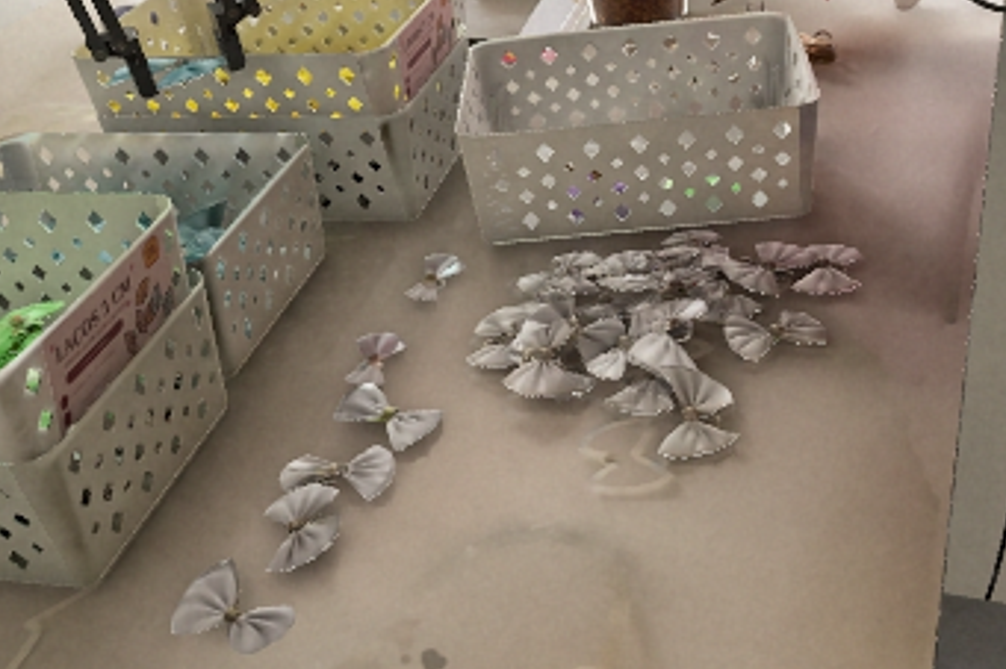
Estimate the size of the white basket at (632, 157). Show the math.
Real span ≈ 17.5 cm
Opposite edges: (459, 144), (816, 110)
Apparent span = √((816 − 459)² + (144 − 110)²) = 359 px
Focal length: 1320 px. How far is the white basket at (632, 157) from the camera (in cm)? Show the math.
Depth = focal length × real span / apparent span = 1320 × 17.5 / 359 = 64.3 cm
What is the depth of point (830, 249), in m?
0.64
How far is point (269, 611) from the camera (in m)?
0.47
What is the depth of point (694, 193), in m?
0.67
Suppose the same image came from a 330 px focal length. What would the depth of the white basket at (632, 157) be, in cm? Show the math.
Depth = focal length × real span / apparent span = 330 × 17.5 / 359 = 16.1 cm
